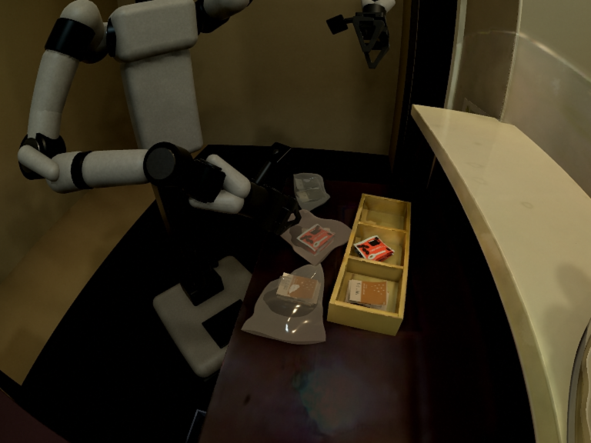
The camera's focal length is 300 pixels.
the spot at pixel x=375, y=298 depth estimate (mm): 484
the spot at pixel x=128, y=241 vs the spot at pixel x=406, y=334 nearer: spot at pixel x=406, y=334
the spot at pixel x=474, y=329 camera range (mm): 447
measured depth of the spot at pixel x=185, y=386 (mm): 1079
deeper object, the spot at pixel x=425, y=244 vs the spot at pixel x=356, y=388: spot at pixel x=425, y=244
